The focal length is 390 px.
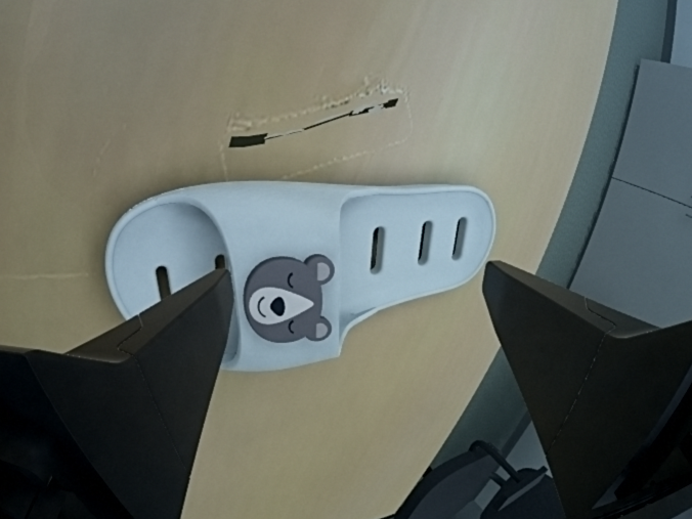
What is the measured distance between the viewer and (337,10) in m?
0.178

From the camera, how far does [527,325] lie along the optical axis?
8.7 centimetres

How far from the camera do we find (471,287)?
0.328 m

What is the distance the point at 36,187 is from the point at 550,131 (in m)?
0.379

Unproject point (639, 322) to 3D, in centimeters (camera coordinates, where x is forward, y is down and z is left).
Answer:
(6.3, 1.3, -6.0)

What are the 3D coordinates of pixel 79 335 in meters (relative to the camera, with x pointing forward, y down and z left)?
(0.175, 0.042, 0.146)

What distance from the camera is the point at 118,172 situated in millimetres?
158

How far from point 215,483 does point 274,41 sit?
0.320 metres

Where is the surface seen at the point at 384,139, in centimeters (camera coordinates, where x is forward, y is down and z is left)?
(22.5, -7.2, -2.3)

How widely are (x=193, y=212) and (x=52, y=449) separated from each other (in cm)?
14.7

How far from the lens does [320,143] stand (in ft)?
0.677

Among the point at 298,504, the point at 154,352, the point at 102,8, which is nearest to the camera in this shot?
the point at 154,352

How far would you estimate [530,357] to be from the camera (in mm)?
86

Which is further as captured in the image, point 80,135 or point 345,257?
point 345,257

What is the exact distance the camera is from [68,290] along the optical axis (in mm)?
164

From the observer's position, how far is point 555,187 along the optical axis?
343 mm

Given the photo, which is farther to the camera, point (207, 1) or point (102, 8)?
point (207, 1)

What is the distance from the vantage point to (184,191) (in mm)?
161

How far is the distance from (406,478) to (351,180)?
1.289ft

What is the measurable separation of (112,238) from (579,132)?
407 mm

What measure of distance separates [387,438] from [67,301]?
31.7cm

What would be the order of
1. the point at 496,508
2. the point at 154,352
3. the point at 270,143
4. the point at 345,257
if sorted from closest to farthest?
the point at 154,352 < the point at 270,143 < the point at 345,257 < the point at 496,508
